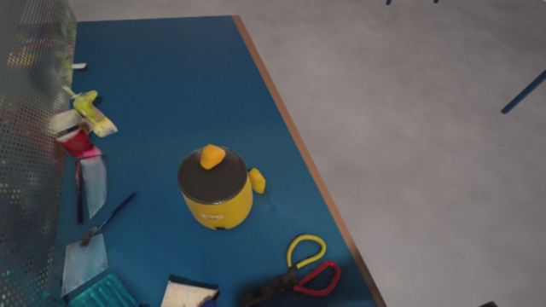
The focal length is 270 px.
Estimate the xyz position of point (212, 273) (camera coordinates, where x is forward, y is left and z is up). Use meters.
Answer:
(0.553, 0.124, -0.246)

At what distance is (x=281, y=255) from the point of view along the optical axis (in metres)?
0.59

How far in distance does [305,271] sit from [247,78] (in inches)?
25.33

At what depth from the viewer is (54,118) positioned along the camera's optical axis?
25.48 inches

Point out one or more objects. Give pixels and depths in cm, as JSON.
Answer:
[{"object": "yellow appliance", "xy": [236, 209], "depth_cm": 55.8}, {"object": "cooking pot lid", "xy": [198, 174], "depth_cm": 53.3}, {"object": "blue utensil", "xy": [91, 232], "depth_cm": 56.5}, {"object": "red yellow handled scissors", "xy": [275, 288], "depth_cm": 53.9}, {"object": "red cup", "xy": [72, 145], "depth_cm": 66.2}]

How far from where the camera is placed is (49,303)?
494 millimetres

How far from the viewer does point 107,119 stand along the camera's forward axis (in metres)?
0.76

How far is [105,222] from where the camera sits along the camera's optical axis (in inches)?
22.87

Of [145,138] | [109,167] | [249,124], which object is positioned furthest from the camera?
[249,124]

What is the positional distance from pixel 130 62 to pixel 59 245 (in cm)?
61.9

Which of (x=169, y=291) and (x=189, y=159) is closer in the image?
(x=169, y=291)

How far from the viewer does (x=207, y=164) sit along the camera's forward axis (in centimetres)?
53.1

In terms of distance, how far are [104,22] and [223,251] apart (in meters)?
1.01

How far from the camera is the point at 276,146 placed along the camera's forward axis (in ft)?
2.52

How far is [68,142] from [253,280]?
548 millimetres

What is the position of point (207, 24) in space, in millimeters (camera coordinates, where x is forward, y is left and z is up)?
(1113, 270, 534)

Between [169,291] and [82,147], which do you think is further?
[82,147]

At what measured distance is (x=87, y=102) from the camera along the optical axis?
2.330 feet
